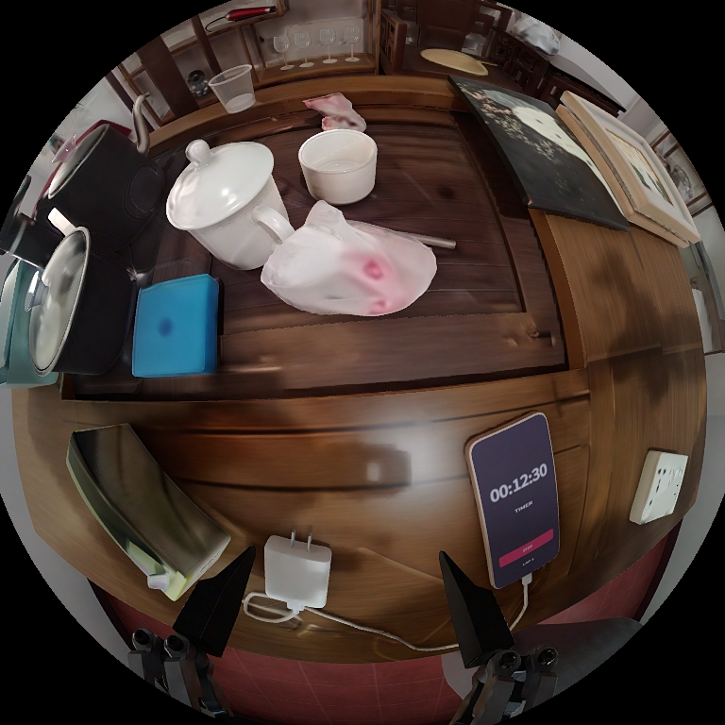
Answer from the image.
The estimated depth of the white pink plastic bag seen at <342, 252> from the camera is 5.9 inches.
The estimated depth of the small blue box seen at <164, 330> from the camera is 7.6 inches.
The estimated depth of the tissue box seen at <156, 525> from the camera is 4.9 inches.
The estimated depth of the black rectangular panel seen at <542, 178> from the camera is 7.5 inches.
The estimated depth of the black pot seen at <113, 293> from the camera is 7.1 inches.
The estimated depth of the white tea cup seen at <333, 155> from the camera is 9.3 inches.
